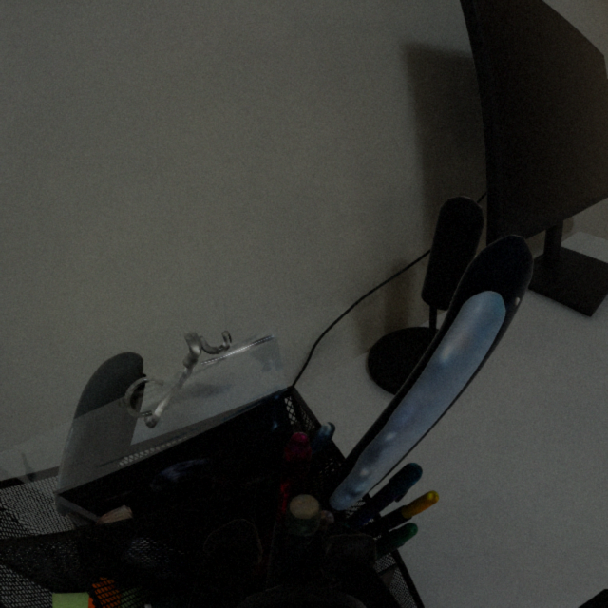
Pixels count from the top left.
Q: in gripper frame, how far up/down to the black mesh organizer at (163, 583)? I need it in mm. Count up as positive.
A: -103
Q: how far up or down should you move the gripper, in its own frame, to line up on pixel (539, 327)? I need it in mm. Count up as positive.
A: -26
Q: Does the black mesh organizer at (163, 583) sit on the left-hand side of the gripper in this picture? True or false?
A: True.
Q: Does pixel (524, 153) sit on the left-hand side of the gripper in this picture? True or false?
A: False.
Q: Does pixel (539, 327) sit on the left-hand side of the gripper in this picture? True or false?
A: False.
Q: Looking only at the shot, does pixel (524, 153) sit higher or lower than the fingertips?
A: Higher.
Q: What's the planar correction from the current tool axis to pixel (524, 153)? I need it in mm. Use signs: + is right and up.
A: 233, 174
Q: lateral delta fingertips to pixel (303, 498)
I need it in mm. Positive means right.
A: 6
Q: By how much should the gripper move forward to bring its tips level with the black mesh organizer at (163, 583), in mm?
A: 7
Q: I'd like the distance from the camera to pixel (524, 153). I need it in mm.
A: 243
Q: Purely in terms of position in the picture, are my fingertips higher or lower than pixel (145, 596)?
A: Higher.
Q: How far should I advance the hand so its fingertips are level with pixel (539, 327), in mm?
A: 239
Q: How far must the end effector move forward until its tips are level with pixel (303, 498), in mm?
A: 6
